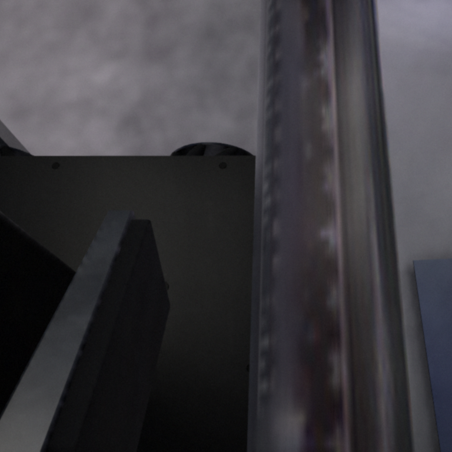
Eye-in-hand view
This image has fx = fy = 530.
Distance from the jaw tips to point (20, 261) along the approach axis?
approximately 20.2 cm
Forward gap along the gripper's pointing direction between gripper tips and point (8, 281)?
approximately 18.2 cm
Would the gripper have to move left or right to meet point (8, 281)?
left
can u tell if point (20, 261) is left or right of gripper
left
